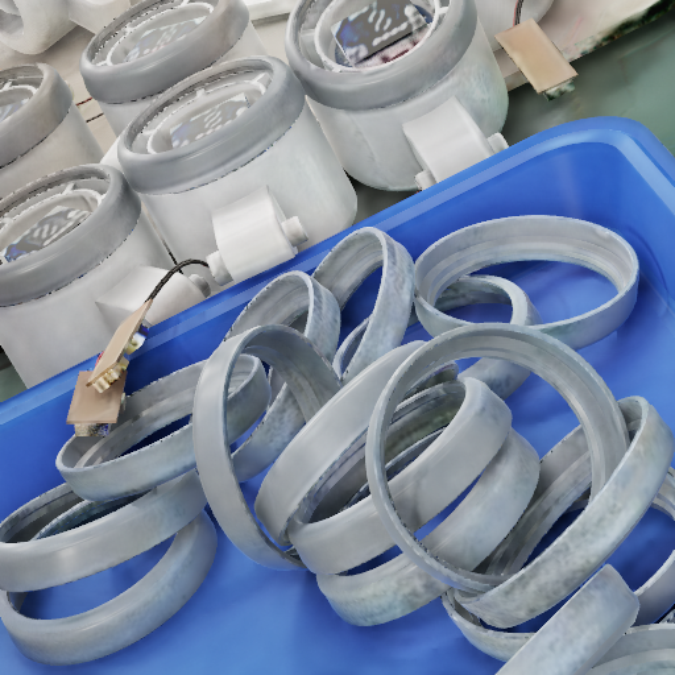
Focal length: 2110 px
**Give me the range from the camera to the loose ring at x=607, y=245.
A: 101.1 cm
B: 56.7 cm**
B

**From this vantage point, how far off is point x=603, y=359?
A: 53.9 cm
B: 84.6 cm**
A

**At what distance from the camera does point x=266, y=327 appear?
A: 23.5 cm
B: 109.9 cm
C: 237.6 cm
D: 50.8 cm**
D

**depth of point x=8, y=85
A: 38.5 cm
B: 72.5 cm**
B

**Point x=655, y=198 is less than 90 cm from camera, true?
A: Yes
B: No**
A

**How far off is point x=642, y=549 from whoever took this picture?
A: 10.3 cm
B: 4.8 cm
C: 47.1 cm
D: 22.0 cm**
C

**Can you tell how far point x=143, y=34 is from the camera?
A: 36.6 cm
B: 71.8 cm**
B

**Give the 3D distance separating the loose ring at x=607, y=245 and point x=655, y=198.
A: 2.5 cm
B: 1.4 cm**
A

